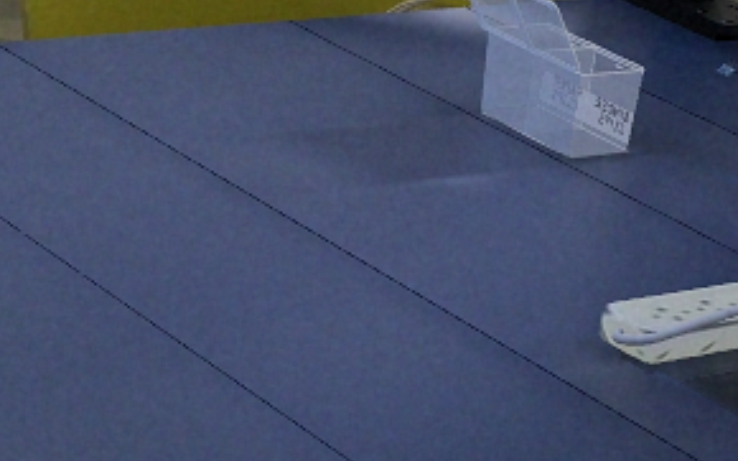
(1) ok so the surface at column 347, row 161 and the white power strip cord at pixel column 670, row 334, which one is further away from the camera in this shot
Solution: the surface at column 347, row 161
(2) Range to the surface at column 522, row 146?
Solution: around 2.40 m
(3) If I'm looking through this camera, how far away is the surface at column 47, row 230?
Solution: around 2.08 m
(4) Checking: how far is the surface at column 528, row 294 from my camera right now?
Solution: around 2.08 m
